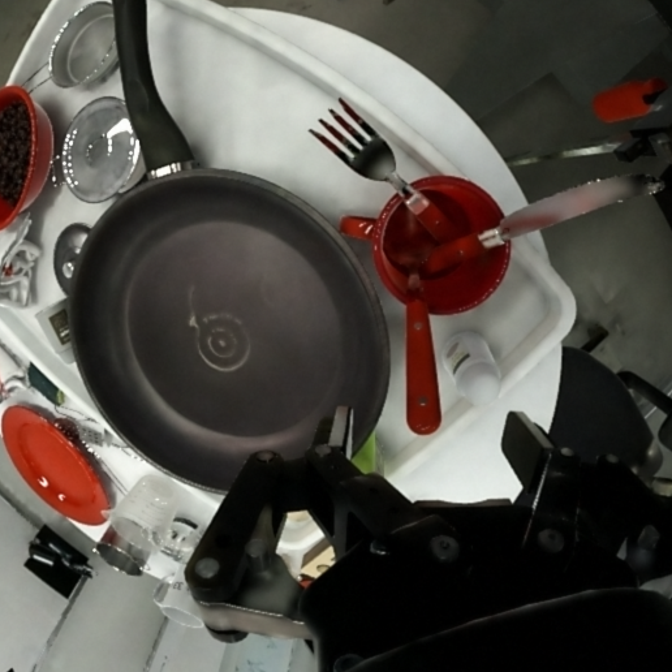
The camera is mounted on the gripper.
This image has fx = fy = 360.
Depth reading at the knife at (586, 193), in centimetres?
15.1 cm
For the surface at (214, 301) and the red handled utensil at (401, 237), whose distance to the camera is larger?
The surface at (214, 301)
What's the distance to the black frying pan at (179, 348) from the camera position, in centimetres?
34.7 cm
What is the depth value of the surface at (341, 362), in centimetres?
33.5 cm
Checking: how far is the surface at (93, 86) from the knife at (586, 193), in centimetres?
43.6 cm
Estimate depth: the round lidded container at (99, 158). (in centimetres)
25.0 cm
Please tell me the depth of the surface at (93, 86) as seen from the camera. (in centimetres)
25.5 cm
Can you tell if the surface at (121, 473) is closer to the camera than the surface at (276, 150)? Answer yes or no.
No
